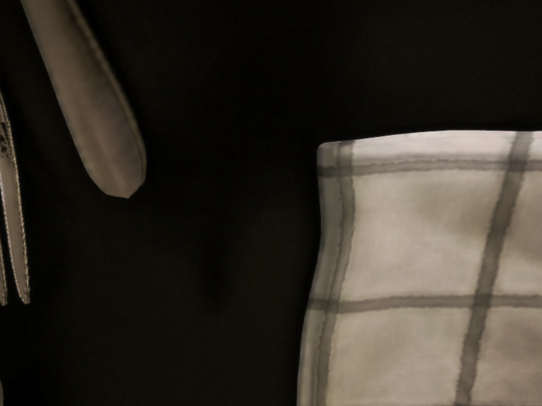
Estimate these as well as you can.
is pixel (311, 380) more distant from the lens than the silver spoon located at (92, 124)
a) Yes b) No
a) Yes
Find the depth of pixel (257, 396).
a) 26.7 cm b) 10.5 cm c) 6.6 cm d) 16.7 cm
d) 16.7 cm
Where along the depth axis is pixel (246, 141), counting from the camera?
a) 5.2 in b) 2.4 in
a) 5.2 in
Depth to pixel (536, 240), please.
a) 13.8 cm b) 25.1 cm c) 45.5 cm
a) 13.8 cm
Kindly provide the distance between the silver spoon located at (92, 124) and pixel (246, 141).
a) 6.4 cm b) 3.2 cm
b) 3.2 cm
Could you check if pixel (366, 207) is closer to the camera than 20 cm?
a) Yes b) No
a) Yes
